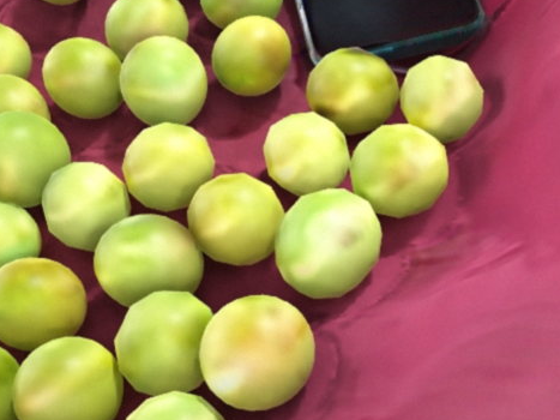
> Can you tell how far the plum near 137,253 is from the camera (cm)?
26.3 cm
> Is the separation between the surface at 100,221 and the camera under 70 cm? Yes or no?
yes
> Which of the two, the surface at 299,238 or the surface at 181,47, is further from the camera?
the surface at 181,47
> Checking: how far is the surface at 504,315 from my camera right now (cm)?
21.0 cm
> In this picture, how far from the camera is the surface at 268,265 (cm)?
29.5 cm
